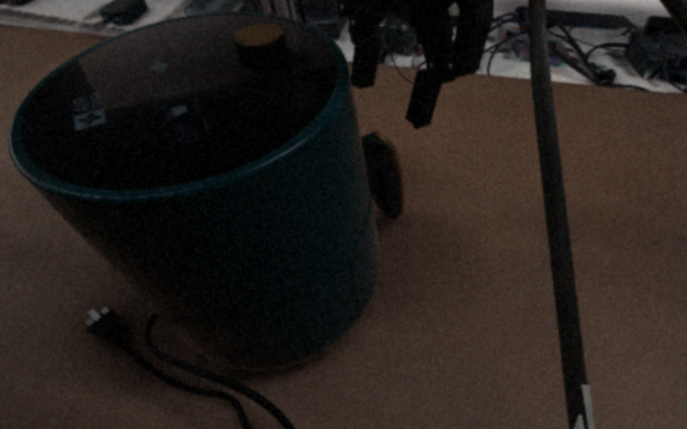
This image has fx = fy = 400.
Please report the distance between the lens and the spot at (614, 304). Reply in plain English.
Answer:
Depth: 15.6 in.
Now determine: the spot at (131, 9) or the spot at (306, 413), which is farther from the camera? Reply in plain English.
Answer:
The spot at (131, 9) sits farther back.
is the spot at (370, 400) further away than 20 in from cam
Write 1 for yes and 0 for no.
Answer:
0
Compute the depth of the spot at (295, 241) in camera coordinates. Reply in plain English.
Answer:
Roughly 10.6 in.
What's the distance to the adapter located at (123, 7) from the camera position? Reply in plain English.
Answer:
Depth: 37.7 in.
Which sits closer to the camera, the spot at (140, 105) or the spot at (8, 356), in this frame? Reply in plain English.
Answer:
That's the spot at (140, 105).
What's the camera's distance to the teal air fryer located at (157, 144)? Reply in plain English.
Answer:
The teal air fryer located at (157, 144) sits about 9.5 in away.
